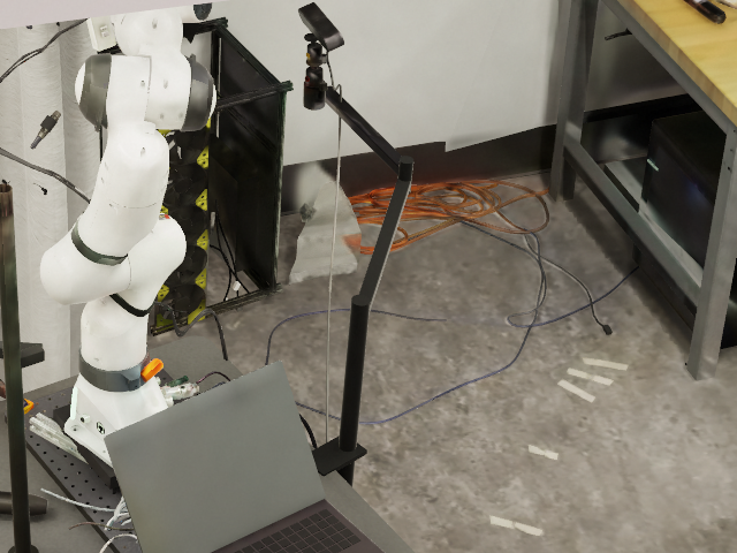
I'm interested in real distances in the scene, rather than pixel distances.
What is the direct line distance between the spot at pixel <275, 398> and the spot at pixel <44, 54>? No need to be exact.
About 0.9m, straight-line.
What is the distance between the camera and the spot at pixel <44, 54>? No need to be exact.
It's 4.2m away.
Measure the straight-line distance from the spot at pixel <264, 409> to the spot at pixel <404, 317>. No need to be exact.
About 2.2m.
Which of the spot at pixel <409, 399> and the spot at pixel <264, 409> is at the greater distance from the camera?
The spot at pixel <409, 399>, it's more distant.
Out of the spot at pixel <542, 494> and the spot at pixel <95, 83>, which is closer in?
Closer: the spot at pixel <95, 83>
